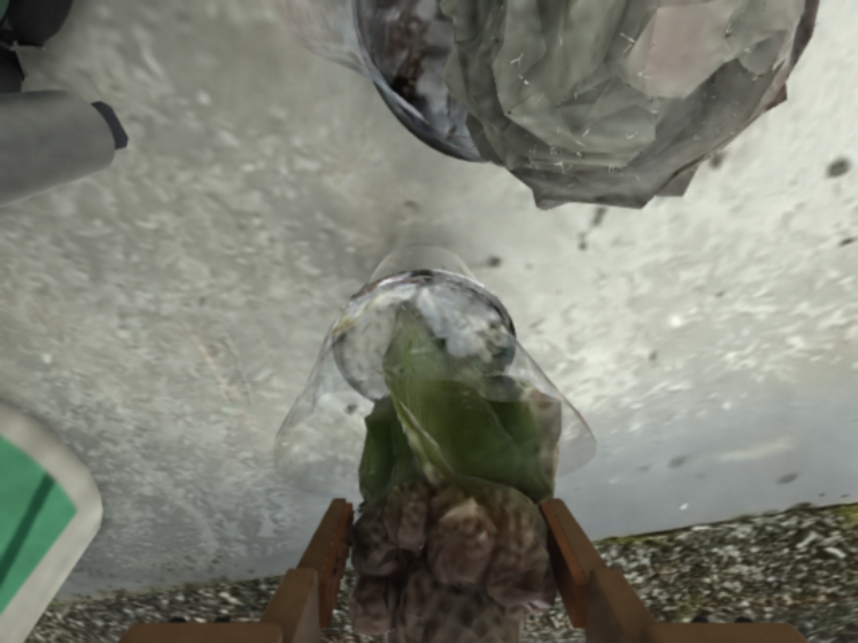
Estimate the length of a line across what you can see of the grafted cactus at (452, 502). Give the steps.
Physical size ~ 11.7 cm
Endpoints: (329, 327), (531, 614)
Apparent size = sqrt((531 - 329)**2 + (614 - 327)**2) = 351 px
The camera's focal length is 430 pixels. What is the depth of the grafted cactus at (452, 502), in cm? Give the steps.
Depth = focal length * physical size / apparent size = 430 * 11.7 / 351 = 14.3 cm
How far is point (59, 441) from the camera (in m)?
0.390
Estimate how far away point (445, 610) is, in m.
0.104
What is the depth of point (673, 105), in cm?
9.7
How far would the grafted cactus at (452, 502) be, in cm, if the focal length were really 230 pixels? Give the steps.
Depth = focal length * physical size / apparent size = 230 * 11.7 / 351 = 7.7 cm
